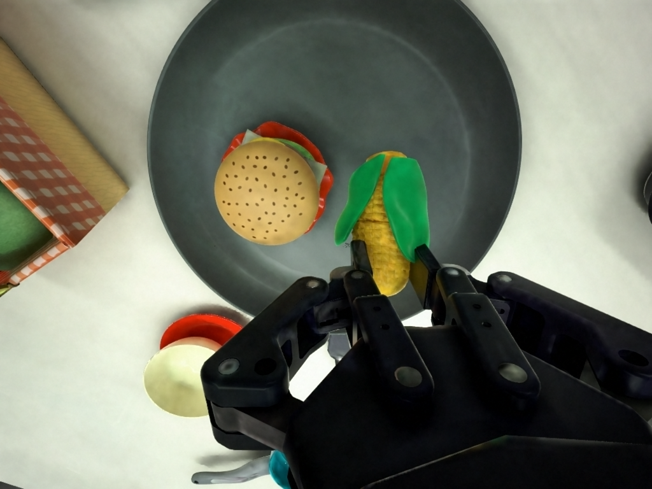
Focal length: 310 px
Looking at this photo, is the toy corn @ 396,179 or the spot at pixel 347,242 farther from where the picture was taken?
the spot at pixel 347,242
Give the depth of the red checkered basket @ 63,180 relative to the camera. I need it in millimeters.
approx. 179 mm
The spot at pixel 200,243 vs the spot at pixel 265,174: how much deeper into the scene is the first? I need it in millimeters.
approx. 69 mm
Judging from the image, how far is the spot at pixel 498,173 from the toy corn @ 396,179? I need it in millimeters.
approx. 108 mm
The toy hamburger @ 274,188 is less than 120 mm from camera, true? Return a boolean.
false
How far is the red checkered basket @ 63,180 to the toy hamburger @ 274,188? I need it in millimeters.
approx. 122 mm
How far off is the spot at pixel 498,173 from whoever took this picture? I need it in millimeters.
approx. 219 mm
